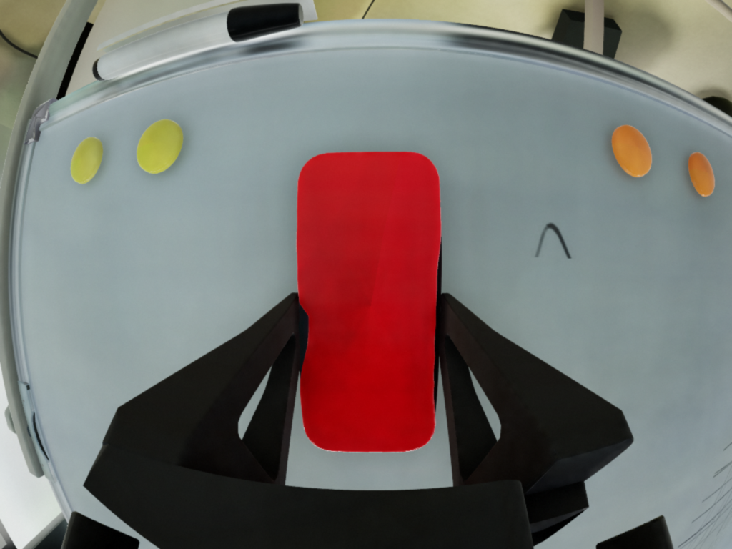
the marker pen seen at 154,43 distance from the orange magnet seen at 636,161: 24.7 centimeters
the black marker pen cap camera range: 10.9 centimeters
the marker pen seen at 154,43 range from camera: 10.9 centimeters
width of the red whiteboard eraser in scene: 4.8 centimeters
